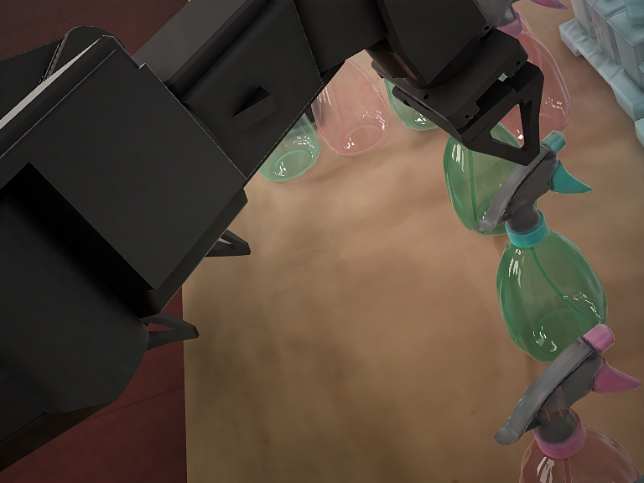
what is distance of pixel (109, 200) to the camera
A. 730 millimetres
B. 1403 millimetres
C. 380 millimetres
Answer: C
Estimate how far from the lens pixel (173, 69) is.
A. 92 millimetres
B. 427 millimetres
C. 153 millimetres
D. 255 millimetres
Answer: B
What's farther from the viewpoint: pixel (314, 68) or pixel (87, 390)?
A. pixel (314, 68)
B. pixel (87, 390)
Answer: A
